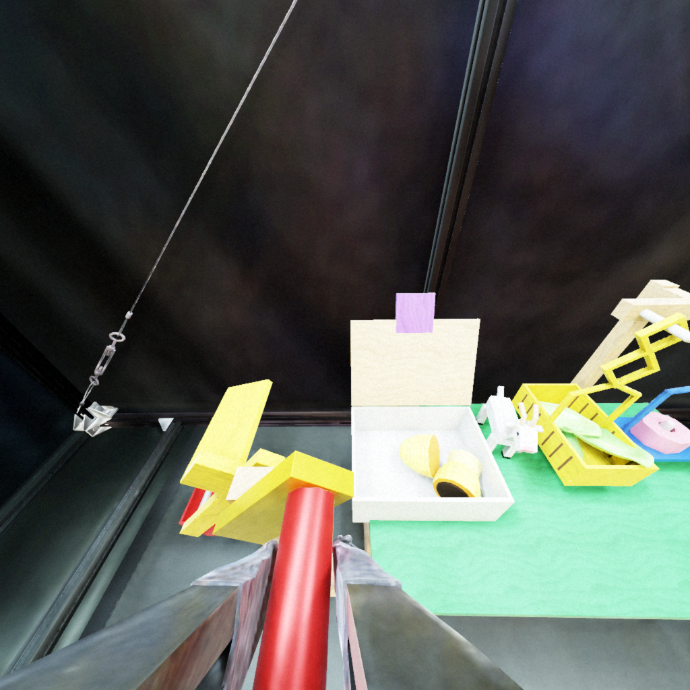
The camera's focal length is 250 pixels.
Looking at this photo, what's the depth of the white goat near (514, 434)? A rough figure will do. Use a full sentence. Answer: From the viewpoint of this photo, the white goat near (514, 434) is 22 cm away.
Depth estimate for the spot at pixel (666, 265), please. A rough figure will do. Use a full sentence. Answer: The camera is separated from the spot at pixel (666, 265) by 30 cm.
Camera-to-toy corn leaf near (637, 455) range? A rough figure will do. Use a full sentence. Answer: The photo places the toy corn leaf near (637, 455) at a depth of 20 cm.
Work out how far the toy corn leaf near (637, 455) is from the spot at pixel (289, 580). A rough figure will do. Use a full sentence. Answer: The straight-line distance between the toy corn leaf near (637, 455) and the spot at pixel (289, 580) is 29 cm.
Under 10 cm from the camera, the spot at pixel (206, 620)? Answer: Yes.
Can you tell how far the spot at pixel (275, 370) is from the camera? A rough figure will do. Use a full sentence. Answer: Relative to the camera, the spot at pixel (275, 370) sits at a depth of 41 cm.
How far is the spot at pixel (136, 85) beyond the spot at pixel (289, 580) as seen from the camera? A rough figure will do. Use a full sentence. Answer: Along the optical axis, the spot at pixel (136, 85) is offset behind the spot at pixel (289, 580) by 14 cm.
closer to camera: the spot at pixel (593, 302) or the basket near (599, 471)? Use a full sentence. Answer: In the comparison between the spot at pixel (593, 302) and the basket near (599, 471), the closer to the camera is the basket near (599, 471).
